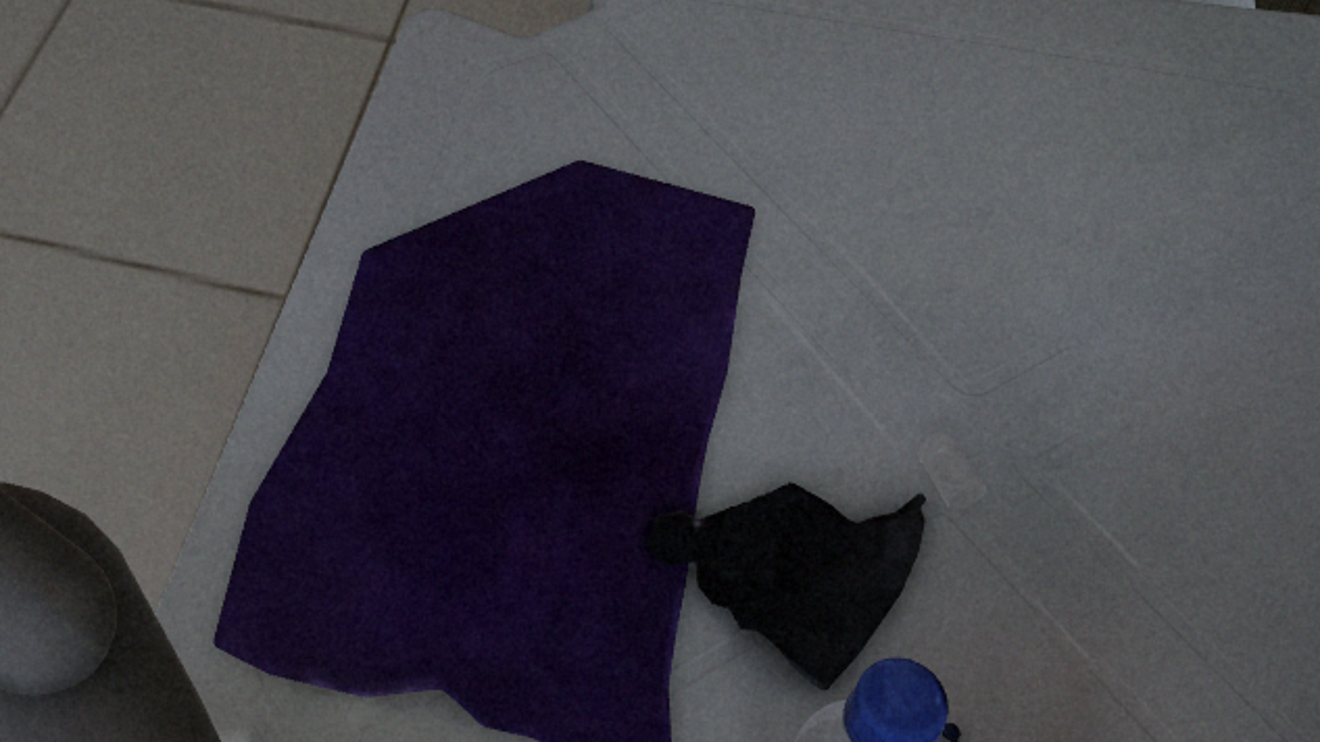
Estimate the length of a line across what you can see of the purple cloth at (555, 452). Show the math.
Physical span ≈ 21.4 cm
Edge pixels: (317, 389), (698, 491)
Apparent span = √((698 - 317)² + (491 - 389)²) = 394 px
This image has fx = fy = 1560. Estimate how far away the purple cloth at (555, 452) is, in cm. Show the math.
Depth = focal length × physical span / apparent span = 1560 × 21.4 / 394 = 84.7 cm
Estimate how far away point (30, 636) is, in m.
0.30
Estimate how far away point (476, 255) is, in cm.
92.3
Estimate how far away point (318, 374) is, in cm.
87.4
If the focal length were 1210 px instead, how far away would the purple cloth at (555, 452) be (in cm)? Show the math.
Depth = focal length × physical span / apparent span = 1210 × 21.4 / 394 = 65.7 cm
